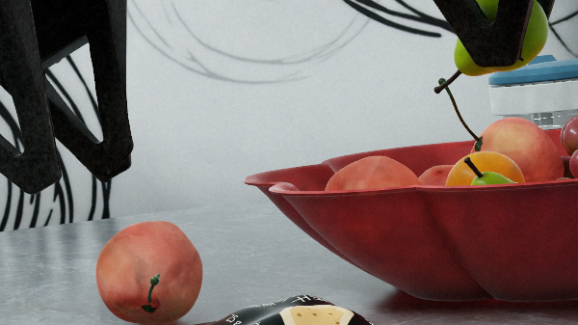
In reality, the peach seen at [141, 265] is 4cm wide.
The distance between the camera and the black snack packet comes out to 57cm.
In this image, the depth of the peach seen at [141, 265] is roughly 64cm.
